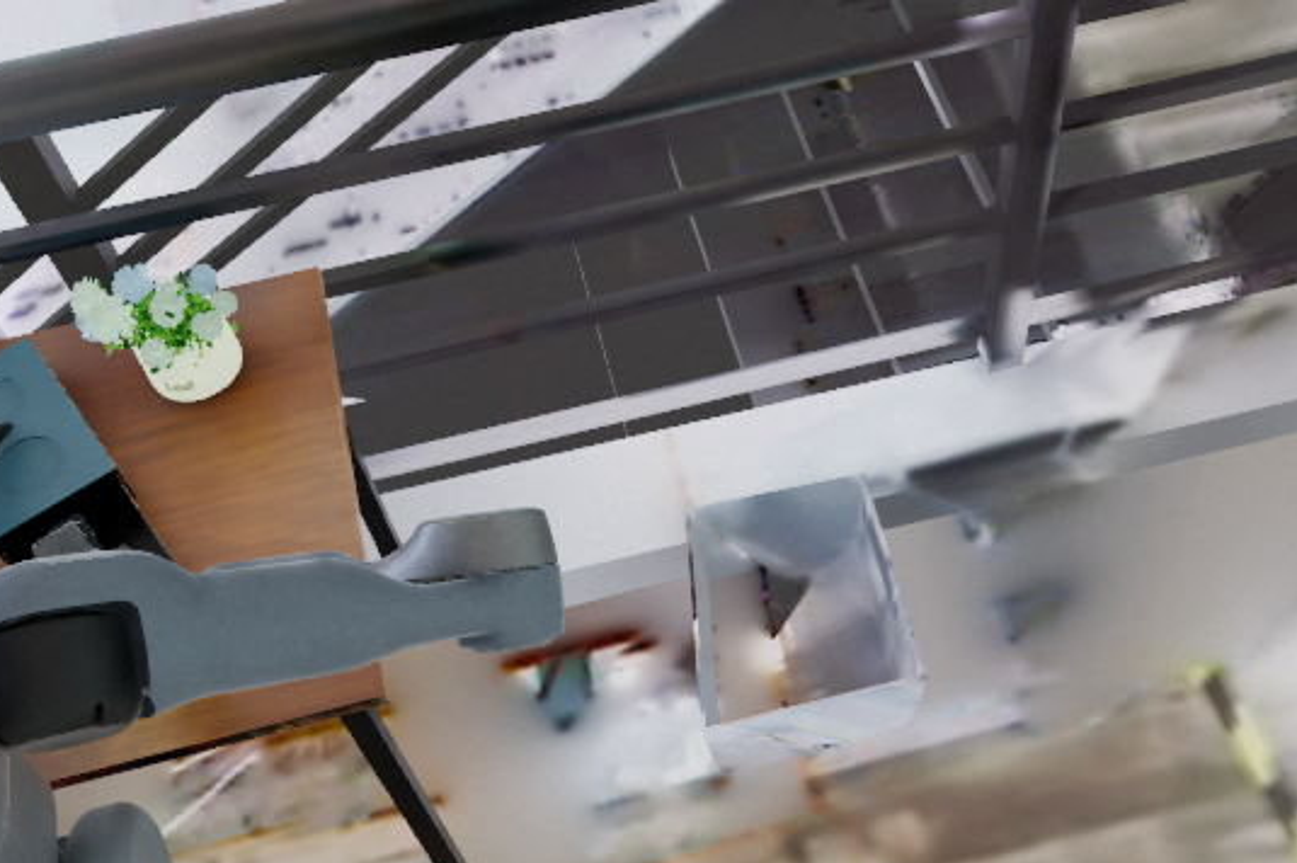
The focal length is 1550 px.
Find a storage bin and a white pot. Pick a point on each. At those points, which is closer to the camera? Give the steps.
Storage bin: pixel (803, 575), depth ≈ 246.1 cm
White pot: pixel (209, 350), depth ≈ 172.9 cm
Depths: 172.9 < 246.1
Closer: white pot
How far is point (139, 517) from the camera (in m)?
1.69
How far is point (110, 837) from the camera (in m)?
1.31
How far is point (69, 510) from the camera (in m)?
1.70
